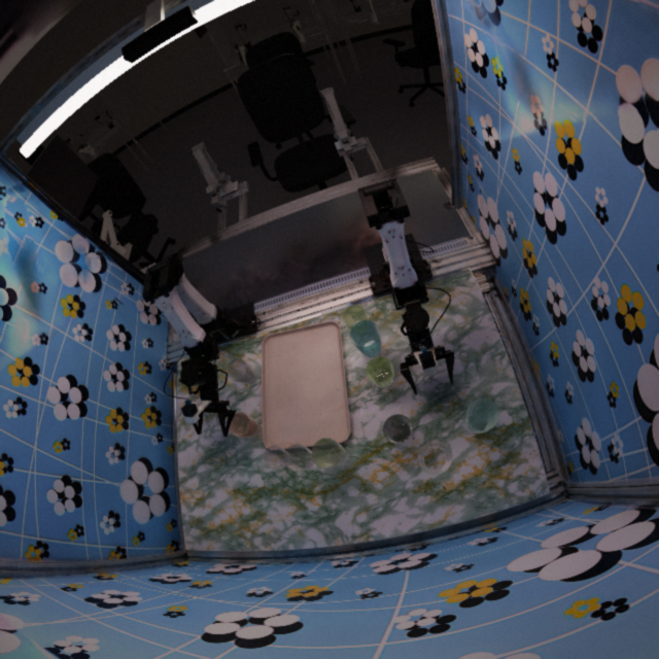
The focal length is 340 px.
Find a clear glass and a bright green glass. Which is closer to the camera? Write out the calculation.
Clear glass: at (234, 371), depth ≈ 106.2 cm
Bright green glass: at (385, 372), depth ≈ 94.9 cm
Compare the depths: 94.9 < 106.2
Answer: bright green glass
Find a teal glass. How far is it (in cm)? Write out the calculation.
Location: (363, 334)
Edges: (354, 324), (380, 350)
Size in the image = √((380 - 354)² + (350 - 324)²) = 37 px
True size ≈ 10.5 cm
Distance from the camera = focal length · true size / size in the image = 340 · 10.5 / 37 = 96.5 cm
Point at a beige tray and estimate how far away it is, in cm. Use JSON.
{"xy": [289, 392], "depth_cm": 101.7}
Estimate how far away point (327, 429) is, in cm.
93.3
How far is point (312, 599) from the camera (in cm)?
47.6
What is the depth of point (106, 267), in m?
1.008
